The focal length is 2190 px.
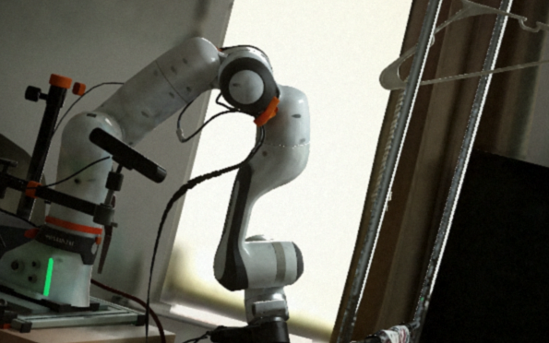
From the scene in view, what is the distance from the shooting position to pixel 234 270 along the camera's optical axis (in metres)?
4.398

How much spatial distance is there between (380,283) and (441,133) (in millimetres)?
462

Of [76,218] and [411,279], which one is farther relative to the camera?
[411,279]

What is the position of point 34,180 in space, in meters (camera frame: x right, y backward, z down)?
(-0.529, -4.820, 0.019)

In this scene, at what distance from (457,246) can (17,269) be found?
1905mm

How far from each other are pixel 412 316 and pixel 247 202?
184.1 cm

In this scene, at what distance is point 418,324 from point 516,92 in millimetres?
1439

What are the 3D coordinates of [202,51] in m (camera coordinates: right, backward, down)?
(-0.142, -4.334, -0.238)

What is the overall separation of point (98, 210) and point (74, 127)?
1.693ft

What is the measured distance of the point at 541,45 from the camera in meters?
6.030

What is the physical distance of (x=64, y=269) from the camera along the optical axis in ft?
14.313

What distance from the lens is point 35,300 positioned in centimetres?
434.9

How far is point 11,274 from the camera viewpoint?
4406mm

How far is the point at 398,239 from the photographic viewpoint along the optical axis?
6.176 meters

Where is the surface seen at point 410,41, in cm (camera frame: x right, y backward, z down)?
(37.9, -614.0, -36.3)

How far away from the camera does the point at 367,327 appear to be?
6.201m

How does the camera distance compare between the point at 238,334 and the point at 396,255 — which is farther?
the point at 396,255

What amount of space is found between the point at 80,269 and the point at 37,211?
1.927 metres

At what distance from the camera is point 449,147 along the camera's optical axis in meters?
6.123

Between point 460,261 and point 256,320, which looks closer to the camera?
point 256,320

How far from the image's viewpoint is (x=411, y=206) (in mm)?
6079
